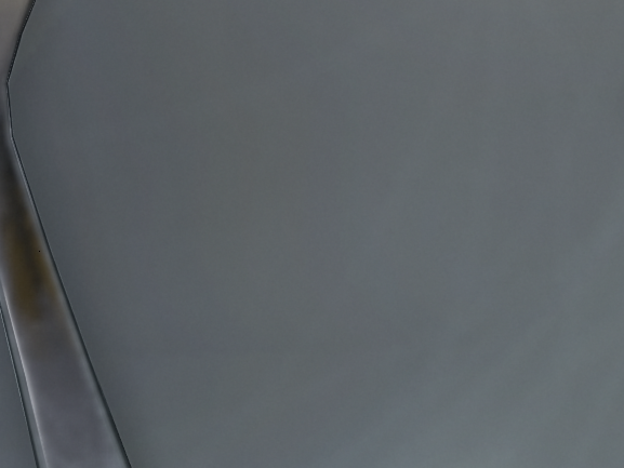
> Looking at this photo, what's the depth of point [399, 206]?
About 5.4 inches
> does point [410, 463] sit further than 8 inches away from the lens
Nope
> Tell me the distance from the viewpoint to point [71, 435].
About 4.9 inches
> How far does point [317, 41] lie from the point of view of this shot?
About 5.1 inches
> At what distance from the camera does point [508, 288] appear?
About 5.7 inches
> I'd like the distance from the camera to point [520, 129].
About 5.5 inches
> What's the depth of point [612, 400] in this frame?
About 6.0 inches
